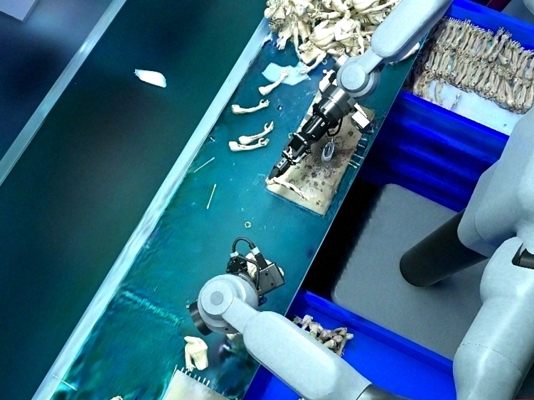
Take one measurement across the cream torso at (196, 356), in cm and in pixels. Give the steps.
Real size ≈ 7.2 cm
Opposite edges: (195, 337), (197, 368)
Size in the image = sqrt((197 - 195)^2 + (368 - 337)^2) = 31 px
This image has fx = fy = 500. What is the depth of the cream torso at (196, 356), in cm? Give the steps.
Distance from the camera = focal length * real size / size in the image = 500 * 7.2 / 31 = 116.1 cm
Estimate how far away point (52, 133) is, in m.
1.353
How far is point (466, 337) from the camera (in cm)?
70.8
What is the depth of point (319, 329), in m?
1.300
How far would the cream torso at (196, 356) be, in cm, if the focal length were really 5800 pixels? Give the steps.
Distance from the camera = focal length * real size / size in the image = 5800 * 7.2 / 31 = 1347.1 cm
